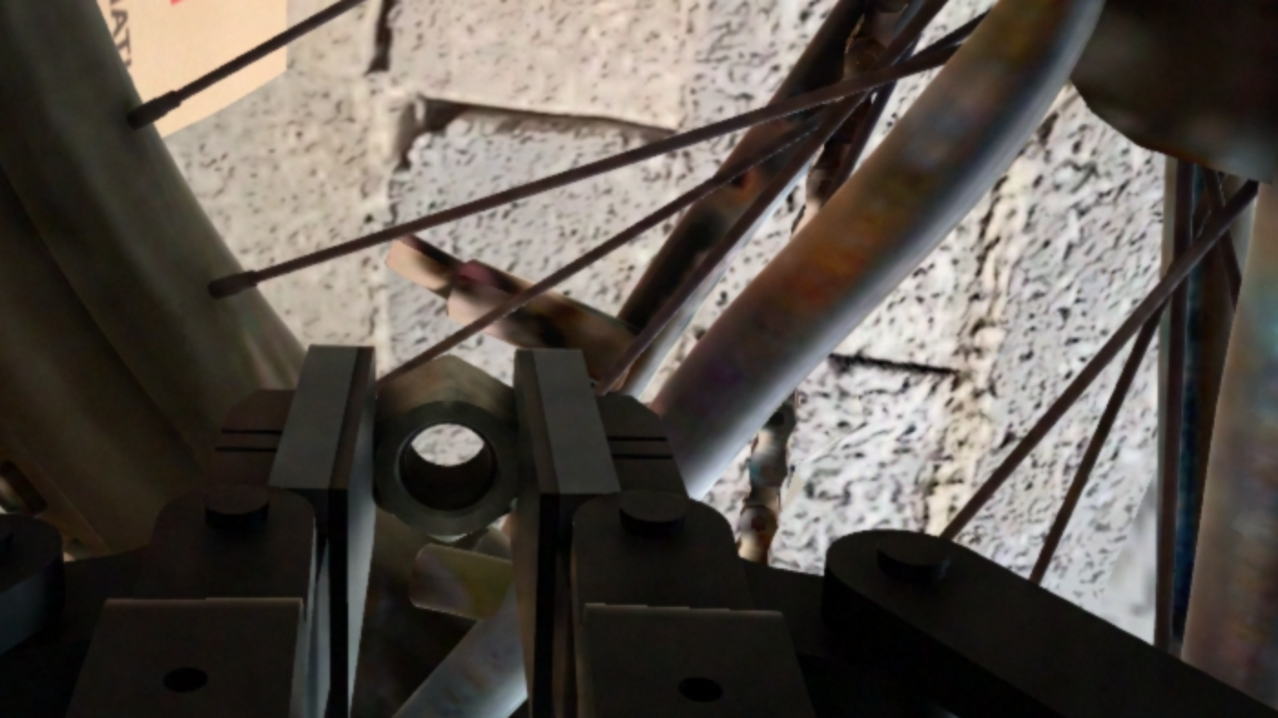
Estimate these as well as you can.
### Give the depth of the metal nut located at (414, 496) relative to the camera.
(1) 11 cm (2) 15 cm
(2) 15 cm

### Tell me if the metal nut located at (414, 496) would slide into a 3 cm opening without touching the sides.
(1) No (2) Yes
(2) Yes

